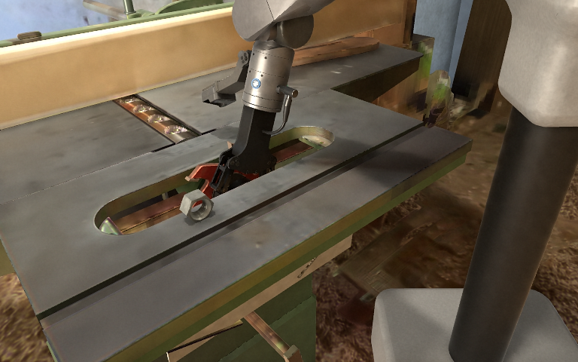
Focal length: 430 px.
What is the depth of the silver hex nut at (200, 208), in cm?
53.4
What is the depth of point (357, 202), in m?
0.549
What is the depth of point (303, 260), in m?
0.513
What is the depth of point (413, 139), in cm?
69.5
